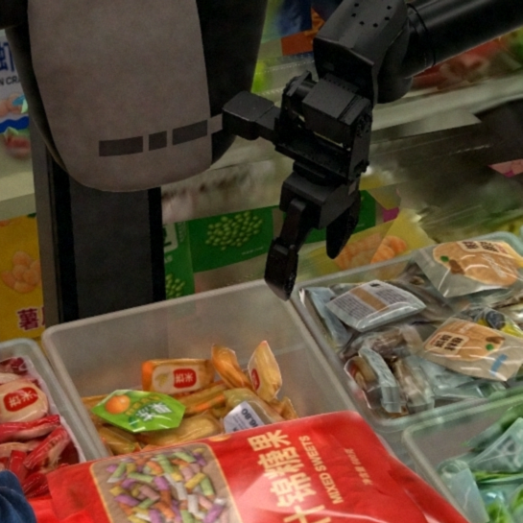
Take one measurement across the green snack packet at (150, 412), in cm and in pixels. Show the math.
Actual size ≈ 10.7 cm
Edge pixels: (95, 406), (182, 417)
Apparent size = √((182 − 95)² + (417 − 406)²) = 88 px
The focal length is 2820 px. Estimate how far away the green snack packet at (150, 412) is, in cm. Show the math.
Distance = focal length × actual size ÷ apparent size = 2820 × 10.7 ÷ 88 = 342.9 cm
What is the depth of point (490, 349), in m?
3.22
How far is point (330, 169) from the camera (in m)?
3.09
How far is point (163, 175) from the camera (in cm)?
331.4
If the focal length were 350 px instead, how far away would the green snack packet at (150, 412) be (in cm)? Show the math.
Distance = focal length × actual size ÷ apparent size = 350 × 10.7 ÷ 88 = 42.6 cm
